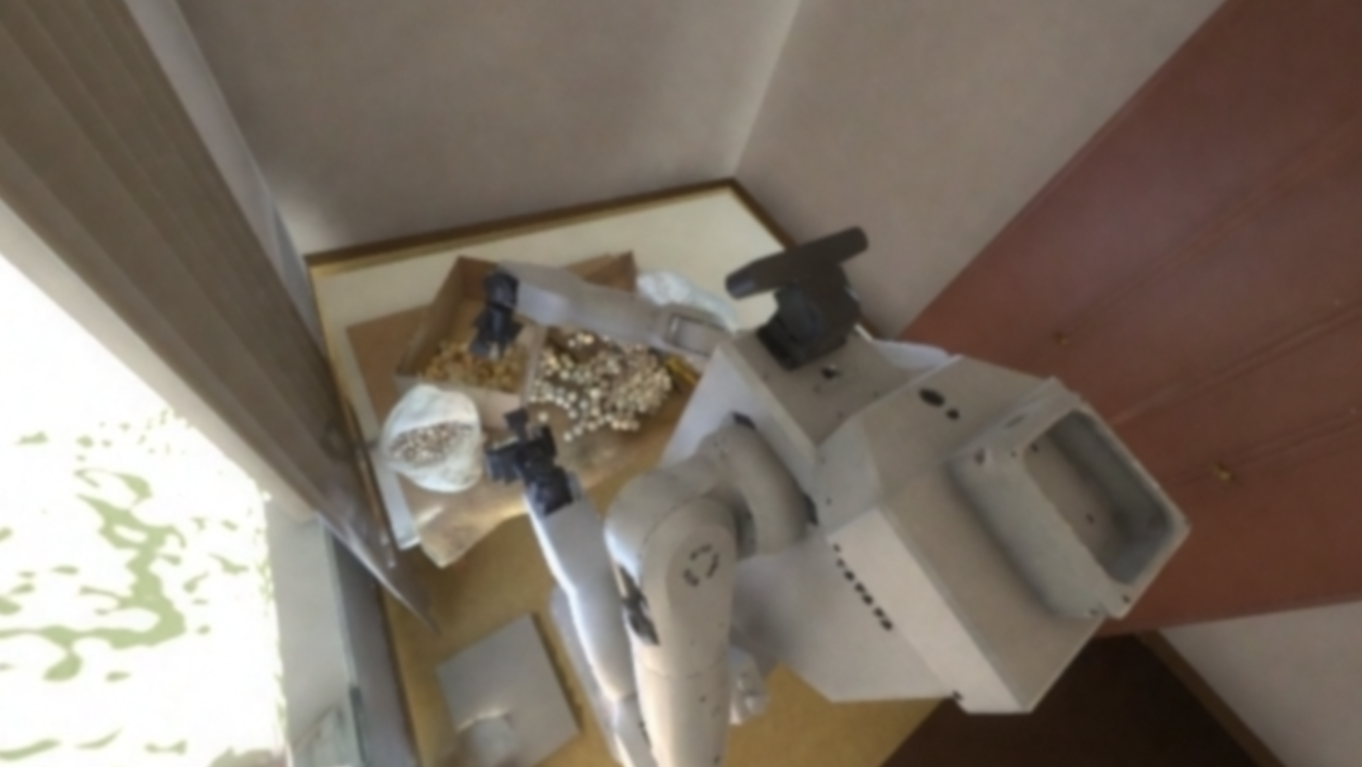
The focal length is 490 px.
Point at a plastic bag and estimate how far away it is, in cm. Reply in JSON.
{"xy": [468, 456], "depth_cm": 101.1}
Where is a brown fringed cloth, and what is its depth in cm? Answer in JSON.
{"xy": [616, 445], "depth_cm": 120.2}
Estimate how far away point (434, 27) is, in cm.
181.0
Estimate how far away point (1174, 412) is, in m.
1.275
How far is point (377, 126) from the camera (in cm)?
198.5
